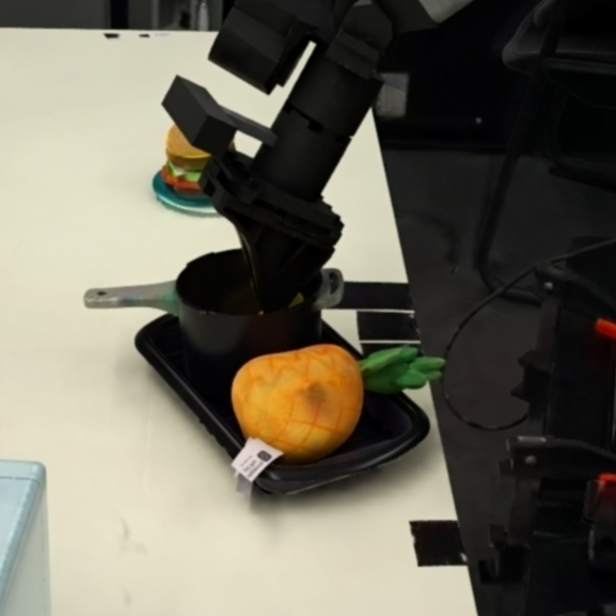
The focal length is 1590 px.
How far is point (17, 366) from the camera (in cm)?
126.4
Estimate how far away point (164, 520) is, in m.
1.103
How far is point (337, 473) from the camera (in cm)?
111.2
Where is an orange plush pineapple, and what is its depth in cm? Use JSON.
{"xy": [321, 390], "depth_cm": 111.8}
